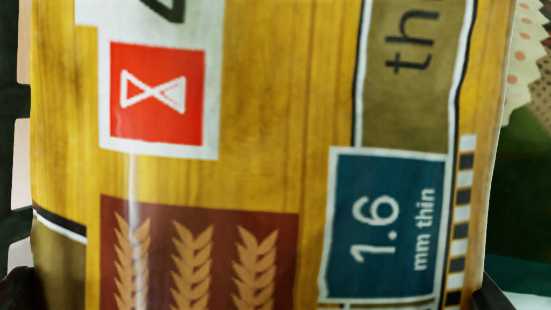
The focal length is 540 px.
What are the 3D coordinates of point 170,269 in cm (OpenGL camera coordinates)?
(-1.6, -1.8, -8.3)

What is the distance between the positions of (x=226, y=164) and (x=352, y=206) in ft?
0.07

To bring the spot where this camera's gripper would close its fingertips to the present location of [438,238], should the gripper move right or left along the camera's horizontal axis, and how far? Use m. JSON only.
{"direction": "right", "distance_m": 0.032}

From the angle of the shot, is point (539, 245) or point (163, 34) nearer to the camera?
point (163, 34)

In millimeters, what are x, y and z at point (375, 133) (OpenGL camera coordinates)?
(15, 3, -80)

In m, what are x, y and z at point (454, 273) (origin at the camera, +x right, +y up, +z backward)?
(0.029, -0.019, -0.088)

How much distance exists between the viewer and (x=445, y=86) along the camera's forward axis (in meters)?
0.08

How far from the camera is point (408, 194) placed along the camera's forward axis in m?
0.08

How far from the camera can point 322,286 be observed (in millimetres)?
83

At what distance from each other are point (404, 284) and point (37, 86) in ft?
0.22

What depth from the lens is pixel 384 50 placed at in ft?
0.26

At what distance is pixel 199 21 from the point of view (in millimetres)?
76

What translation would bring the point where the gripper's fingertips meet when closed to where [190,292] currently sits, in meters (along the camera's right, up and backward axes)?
(-0.007, 0.004, 0.023)

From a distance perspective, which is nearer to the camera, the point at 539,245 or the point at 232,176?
the point at 232,176

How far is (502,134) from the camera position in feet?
0.37

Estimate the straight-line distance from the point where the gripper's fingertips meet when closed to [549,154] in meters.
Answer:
0.07

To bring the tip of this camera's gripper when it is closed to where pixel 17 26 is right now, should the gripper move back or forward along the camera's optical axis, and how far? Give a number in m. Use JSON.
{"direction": "forward", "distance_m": 0.040}

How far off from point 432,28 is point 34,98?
0.216 feet

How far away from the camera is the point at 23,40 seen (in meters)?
0.23

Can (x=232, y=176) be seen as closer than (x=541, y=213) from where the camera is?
Yes

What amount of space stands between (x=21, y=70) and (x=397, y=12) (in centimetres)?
20.3

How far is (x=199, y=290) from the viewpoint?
0.273ft

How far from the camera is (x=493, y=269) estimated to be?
0.419 feet
